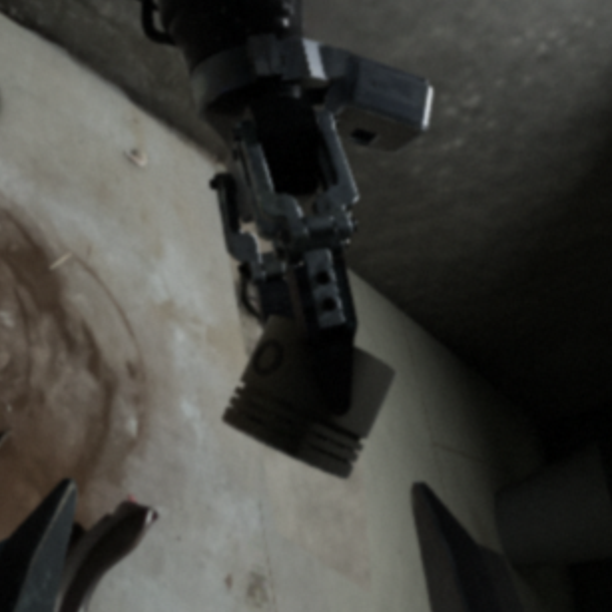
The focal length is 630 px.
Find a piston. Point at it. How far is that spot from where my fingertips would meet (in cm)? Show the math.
Where the fingertips would meet: at (243, 473), depth ≈ 16.1 cm
Piston: at (313, 433), depth ≈ 24.3 cm
Forward = object depth − fingertip depth = 24.3 − 16.1 = 8.2 cm
Right of the fingertips ≈ 2.6 cm
Down from the fingertips ≈ 0.5 cm
Distance = √(forward² + right² + down²) = √(8.2² + 2.6² + 0.5²) = 8.6 cm
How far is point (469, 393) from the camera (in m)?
1.518
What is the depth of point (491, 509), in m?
1.323
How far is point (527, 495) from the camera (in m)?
1.300
